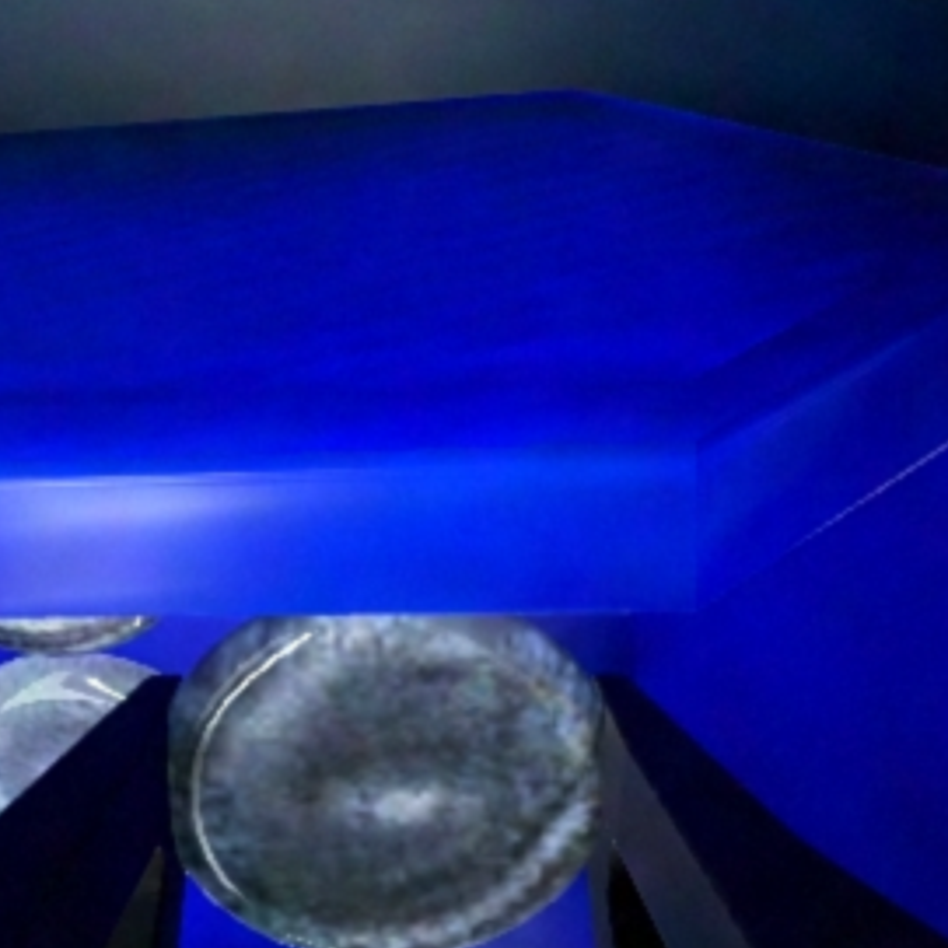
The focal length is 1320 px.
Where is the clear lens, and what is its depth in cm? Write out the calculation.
Location: (355, 809)
Edges: (168, 791), (601, 785)
Apparent size = sqrt((601 - 168)^2 + (791 - 785)^2) = 433 px
Real size ≈ 3.5 cm
Distance = focal length * real size / apparent size = 1320 * 3.5 / 433 = 10.7 cm
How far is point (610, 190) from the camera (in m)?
0.088
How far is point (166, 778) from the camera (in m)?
0.104
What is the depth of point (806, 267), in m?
0.068
